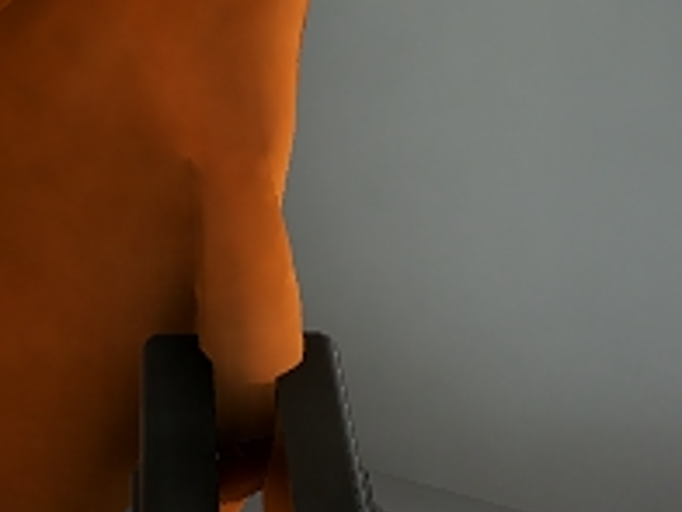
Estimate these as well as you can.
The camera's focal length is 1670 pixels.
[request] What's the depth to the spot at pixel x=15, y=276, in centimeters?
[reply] That's 17 cm.
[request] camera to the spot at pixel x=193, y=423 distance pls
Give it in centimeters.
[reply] That's 15 cm.
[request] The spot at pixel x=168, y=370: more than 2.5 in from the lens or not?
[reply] yes
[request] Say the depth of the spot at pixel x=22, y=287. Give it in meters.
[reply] Depth: 0.17 m.
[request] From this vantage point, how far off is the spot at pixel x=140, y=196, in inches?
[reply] Approximately 7 in.
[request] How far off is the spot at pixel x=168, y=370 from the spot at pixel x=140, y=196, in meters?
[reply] That's roughly 0.02 m.
